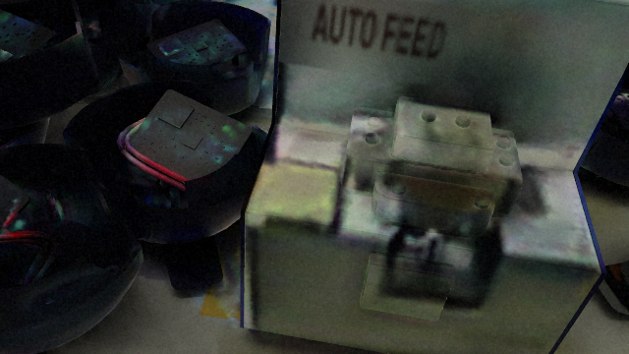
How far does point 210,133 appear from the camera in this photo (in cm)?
29.2

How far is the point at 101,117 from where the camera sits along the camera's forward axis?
0.30m

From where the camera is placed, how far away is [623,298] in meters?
0.28

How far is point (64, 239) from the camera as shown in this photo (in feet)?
0.88

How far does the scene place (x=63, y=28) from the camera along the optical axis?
12.43 inches

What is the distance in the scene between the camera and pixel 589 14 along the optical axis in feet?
0.61

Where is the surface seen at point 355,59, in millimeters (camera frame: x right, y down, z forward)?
(15, -43, 209)

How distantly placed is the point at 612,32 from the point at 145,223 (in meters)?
0.20

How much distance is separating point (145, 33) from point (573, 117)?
301 millimetres

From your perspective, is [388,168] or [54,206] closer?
[388,168]

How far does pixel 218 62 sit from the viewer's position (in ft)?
1.16

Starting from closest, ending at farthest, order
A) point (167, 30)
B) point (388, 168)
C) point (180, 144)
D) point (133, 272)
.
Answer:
point (388, 168) → point (133, 272) → point (180, 144) → point (167, 30)

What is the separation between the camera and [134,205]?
0.25 m

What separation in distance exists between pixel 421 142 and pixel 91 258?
0.16 meters

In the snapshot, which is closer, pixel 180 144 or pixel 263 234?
pixel 263 234

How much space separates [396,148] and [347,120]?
0.118 feet

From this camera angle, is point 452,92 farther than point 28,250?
No

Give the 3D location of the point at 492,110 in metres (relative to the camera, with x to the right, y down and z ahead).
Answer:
(0.067, -0.025, 0.215)

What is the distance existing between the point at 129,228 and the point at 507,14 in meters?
0.17

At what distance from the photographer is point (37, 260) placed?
0.824 ft

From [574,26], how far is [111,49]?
261mm

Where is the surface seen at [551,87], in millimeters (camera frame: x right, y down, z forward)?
(85, -32, 205)

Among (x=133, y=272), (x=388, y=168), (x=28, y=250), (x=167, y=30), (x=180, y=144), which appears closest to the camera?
(x=388, y=168)
